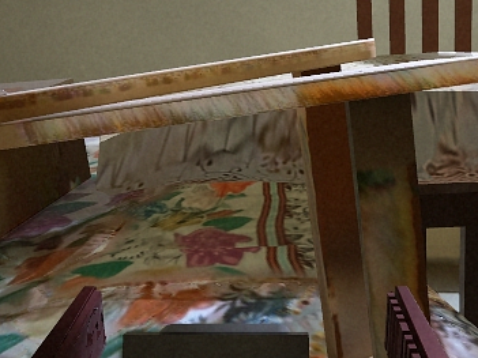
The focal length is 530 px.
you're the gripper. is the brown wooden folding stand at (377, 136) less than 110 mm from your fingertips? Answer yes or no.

No

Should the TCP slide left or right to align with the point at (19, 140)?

Should be left.

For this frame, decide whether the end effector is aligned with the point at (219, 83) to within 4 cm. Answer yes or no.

No

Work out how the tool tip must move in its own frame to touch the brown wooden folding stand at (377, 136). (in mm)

You'd move 74 mm right, 18 mm up and 162 mm forward.

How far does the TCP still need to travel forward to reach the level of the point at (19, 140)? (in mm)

Around 140 mm forward.

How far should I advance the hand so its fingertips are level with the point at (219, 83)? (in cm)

Roughly 20.9 cm ahead of the tips.

